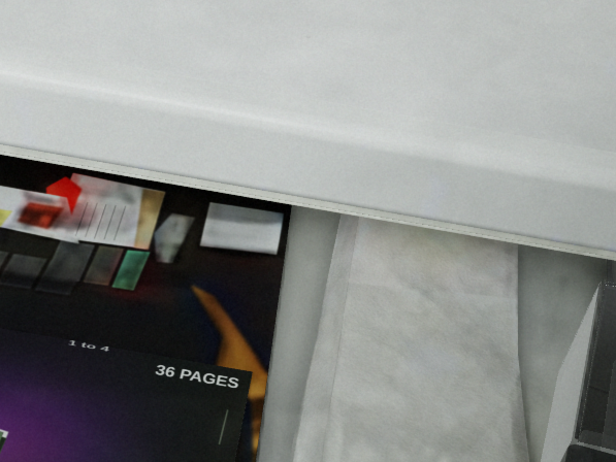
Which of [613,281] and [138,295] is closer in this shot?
[138,295]

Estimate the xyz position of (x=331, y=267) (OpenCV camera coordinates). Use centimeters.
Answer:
(1.2, 1.9, 47.4)

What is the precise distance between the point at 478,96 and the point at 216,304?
217mm

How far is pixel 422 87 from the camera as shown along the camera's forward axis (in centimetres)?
27.1

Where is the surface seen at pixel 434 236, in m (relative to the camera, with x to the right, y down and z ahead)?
(0.067, 0.003, 0.483)

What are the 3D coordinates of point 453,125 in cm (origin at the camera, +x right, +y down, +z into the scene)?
(4.1, -3.0, 26.0)

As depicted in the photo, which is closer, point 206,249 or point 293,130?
point 293,130

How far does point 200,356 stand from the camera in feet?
1.406

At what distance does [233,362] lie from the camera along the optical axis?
1.406 ft

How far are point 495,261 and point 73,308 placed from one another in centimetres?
21.6

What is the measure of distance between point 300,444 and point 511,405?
0.099 metres

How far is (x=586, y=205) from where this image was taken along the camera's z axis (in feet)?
0.856

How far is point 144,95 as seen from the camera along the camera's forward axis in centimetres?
25.4

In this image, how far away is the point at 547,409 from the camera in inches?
17.19

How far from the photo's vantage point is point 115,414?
1.308 feet

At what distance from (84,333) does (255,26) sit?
0.204 metres

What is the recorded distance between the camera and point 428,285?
0.459 metres

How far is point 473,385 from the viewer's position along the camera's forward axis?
16.45 inches

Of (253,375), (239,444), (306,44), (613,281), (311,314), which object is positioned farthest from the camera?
(613,281)

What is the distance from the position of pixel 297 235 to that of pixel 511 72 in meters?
0.230

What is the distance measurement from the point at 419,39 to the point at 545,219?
0.070m

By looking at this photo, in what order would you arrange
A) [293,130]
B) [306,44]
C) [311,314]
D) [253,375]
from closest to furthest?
1. [293,130]
2. [306,44]
3. [253,375]
4. [311,314]

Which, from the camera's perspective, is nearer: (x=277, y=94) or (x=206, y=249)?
(x=277, y=94)
